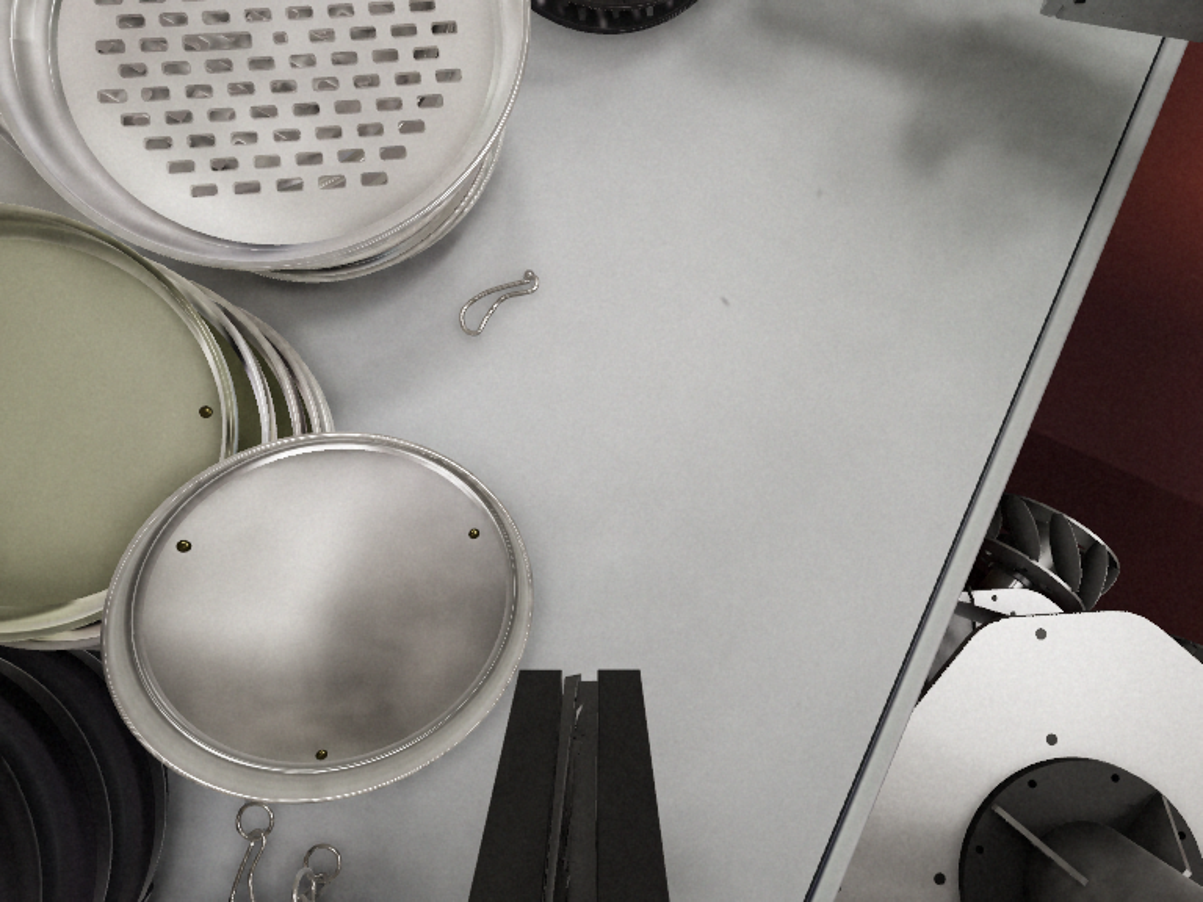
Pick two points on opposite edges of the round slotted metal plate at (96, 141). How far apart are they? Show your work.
Physical size ≈ 13.4 cm
Edges: (12, 135), (499, 135)
Size in the image = 499 - 12 = 487 px
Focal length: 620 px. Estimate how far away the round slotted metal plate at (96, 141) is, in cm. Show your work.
Distance = focal length · physical size / size in the image = 620 · 13.4 / 487 = 17.1 cm
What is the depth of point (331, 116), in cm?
18.6
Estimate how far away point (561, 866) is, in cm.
6.6
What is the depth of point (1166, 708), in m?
0.657
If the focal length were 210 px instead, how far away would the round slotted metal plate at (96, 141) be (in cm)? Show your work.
Distance = focal length · physical size / size in the image = 210 · 13.4 / 487 = 5.8 cm
